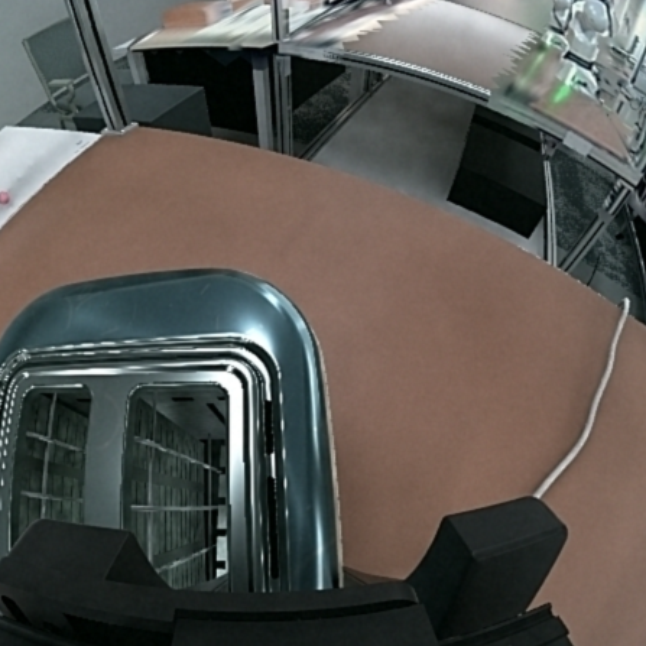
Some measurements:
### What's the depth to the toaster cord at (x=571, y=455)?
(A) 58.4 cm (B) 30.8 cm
(B)

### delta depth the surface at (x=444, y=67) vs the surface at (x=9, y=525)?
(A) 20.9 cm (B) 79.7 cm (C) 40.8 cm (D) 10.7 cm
(B)

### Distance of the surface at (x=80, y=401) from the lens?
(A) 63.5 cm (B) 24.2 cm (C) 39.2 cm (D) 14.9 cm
(D)

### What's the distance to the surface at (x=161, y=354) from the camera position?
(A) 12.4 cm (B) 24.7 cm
(A)

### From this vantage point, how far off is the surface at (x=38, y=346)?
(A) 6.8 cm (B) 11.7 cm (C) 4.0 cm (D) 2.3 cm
(B)

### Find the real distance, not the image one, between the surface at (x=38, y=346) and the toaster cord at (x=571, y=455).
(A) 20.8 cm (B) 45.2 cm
(B)

